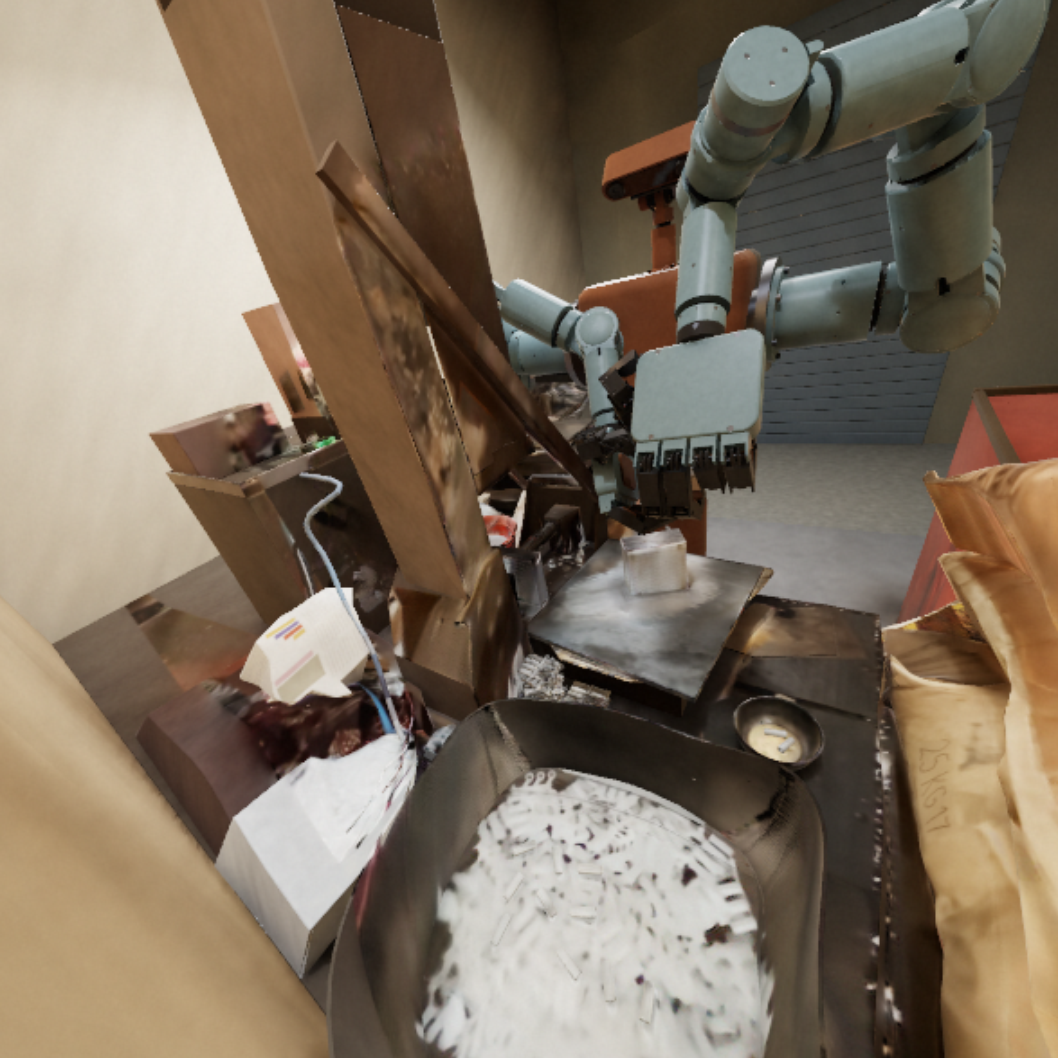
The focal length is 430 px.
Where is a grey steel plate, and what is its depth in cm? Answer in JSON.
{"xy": [696, 619], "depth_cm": 66.6}
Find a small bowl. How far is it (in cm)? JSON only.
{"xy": [806, 743], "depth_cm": 56.1}
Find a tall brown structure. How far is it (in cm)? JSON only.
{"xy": [370, 188], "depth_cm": 38.0}
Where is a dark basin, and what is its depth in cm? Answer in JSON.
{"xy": [730, 795], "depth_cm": 45.0}
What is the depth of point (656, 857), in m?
0.466
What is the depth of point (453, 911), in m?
0.456
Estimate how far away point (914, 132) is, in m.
0.434
